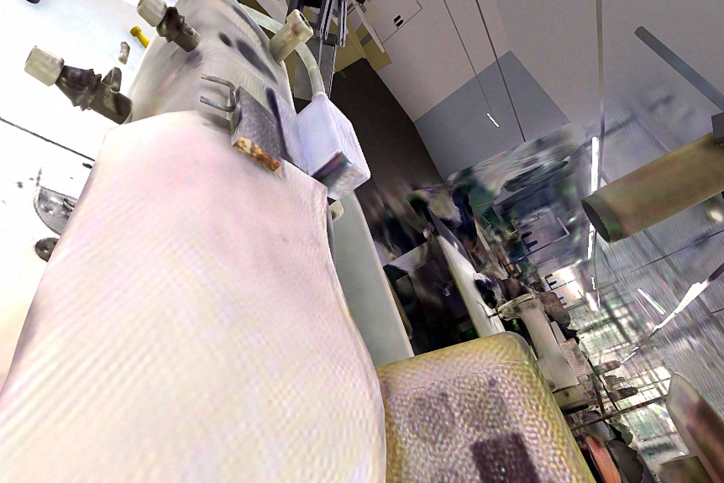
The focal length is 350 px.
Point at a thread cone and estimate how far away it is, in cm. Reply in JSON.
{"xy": [633, 211], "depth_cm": 22.4}
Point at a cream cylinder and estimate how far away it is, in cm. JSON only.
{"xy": [295, 23], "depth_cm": 22.0}
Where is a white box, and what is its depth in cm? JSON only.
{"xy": [337, 140], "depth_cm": 18.6}
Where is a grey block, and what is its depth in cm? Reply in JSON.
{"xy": [260, 147], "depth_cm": 14.9}
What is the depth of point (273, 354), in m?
0.101
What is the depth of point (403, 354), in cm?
82.7
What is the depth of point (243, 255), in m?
0.115
